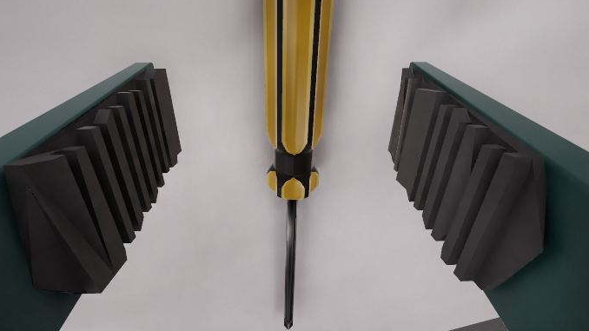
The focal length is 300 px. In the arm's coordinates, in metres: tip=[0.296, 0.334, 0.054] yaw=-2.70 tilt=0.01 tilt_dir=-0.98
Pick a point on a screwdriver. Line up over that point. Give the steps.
Screwdriver: at (307, 25)
Where the gripper would land: (282, 88)
Gap right in the image ≈ 0.008 m
Gap up in the image ≈ 0.019 m
Image right, in the arm's axes = (cos(yaw), sin(yaw)) = (cos(-2.70), sin(-2.70)) = (-0.904, -0.427)
Image up, in the arm's axes = (-sin(yaw), cos(yaw)) = (0.427, -0.904)
Move = gap right × image right + gap up × image up = 0.008 × (-0.904, -0.427) + 0.019 × (0.427, -0.904) = (0.001, -0.021) m
New position = tip + move = (0.296, 0.334) + (0.001, -0.021) = (0.297, 0.313) m
Length of the move = √(0.001² + (-0.021)²) = 0.021 m
Lined up before the move (within 0.02 m)? 0.021 ≥ 0.02, so no
